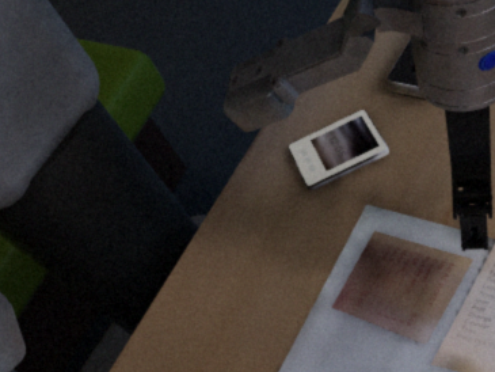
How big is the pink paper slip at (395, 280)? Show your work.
Physical size ≈ 8.9 cm
Endpoints: (355, 264), (450, 302)
Apparent size = sqrt((450 - 355)^2 + (302 - 264)^2) = 102 px
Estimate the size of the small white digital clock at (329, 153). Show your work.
Physical size ≈ 8.7 cm
Endpoints: (298, 168), (378, 130)
Apparent size = sqrt((378 - 298)^2 + (168 - 130)^2) = 89 px
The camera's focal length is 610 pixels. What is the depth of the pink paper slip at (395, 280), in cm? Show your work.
Distance from the camera = focal length * physical size / apparent size = 610 * 8.9 / 102 = 53.2 cm
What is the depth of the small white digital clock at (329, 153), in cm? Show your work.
Distance from the camera = focal length * physical size / apparent size = 610 * 8.7 / 89 = 59.6 cm
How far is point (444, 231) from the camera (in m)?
0.535
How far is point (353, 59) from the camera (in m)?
0.343
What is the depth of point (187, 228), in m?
0.762
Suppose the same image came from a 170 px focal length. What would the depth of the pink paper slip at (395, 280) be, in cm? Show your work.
Distance from the camera = focal length * physical size / apparent size = 170 * 8.9 / 102 = 14.8 cm
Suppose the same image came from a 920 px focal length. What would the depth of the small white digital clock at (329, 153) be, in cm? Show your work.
Distance from the camera = focal length * physical size / apparent size = 920 * 8.7 / 89 = 89.9 cm
